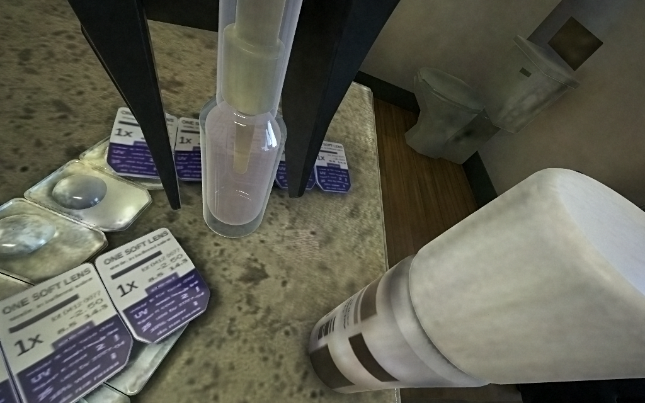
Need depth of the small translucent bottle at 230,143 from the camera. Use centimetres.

8.9 cm

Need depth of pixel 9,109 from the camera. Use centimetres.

14.2 cm

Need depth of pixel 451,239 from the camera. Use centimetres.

5.6 cm

